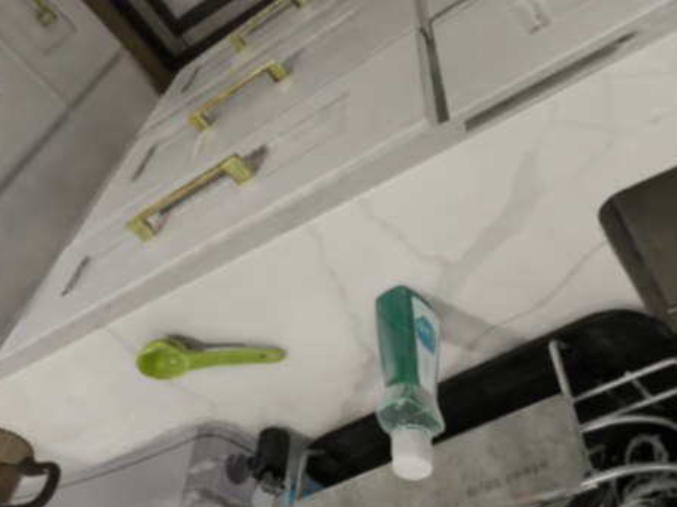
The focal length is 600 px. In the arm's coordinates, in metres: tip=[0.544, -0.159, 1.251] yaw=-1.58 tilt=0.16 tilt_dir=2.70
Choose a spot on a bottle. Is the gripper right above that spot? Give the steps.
Bottle: pixel (418, 358)
Spot straight below the gripper: above the image
Error right in the image ≈ 0.041 m
Error up in the image ≈ -0.227 m
Image right, in the arm's axes = (cos(yaw), sin(yaw)) = (cos(-1.58), sin(-1.58)) = (-0.009, -1.000)
Image up, in the arm's axes = (-sin(yaw), cos(yaw)) = (1.000, -0.009)
Move = error right × image right + error up × image up = 0.041 × (-0.009, -1.000) + (-0.227) × (1.000, -0.009) = (-0.227, -0.039) m
Goal = tip + move = (0.544, -0.159) + (-0.227, -0.039) = (0.317, -0.198) m
Distance to move = √((-0.227)² + (-0.039)²) = 0.230 m
Lined up (within 0.02 m)? 0.230 ≥ 0.02, so no
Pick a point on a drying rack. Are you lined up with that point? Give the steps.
Drying rack: pixel (505, 435)
Spot straight below the gripper: above the image
Error right in the image ≈ 0.102 m
Error up in the image ≈ -0.274 m
Image right, in the arm's axes = (cos(yaw), sin(yaw)) = (cos(-1.58), sin(-1.58)) = (-0.009, -1.000)
Image up, in the arm's axes = (-sin(yaw), cos(yaw)) = (1.000, -0.009)
Move = error right × image right + error up × image up = 0.102 × (-0.009, -1.000) + (-0.274) × (1.000, -0.009) = (-0.275, -0.100) m
Goal = tip + move = (0.544, -0.159) + (-0.275, -0.100) = (0.269, -0.259) m
Distance to move = √((-0.275)² + (-0.100)²) = 0.293 m
Lined up (within 0.02 m)? 0.293 ≥ 0.02, so no
